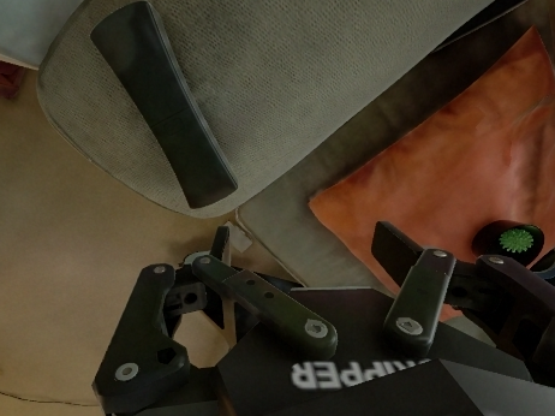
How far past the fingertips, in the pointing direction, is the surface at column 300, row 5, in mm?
About 133mm, forward only.

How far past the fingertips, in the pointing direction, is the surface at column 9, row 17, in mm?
About 144mm, forward only.

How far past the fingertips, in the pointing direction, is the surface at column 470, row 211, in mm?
About 251mm, forward only.

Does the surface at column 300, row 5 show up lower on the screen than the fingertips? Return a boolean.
False.

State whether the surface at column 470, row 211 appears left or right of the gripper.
Confirmed: right.

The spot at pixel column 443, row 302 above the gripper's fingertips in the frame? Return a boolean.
False.

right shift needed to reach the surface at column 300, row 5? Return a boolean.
true

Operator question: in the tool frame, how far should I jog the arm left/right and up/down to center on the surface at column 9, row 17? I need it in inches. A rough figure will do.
It's 10in to the left and 6in up.

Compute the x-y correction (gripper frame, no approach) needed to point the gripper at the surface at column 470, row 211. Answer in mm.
Go 328mm to the right and 83mm down.

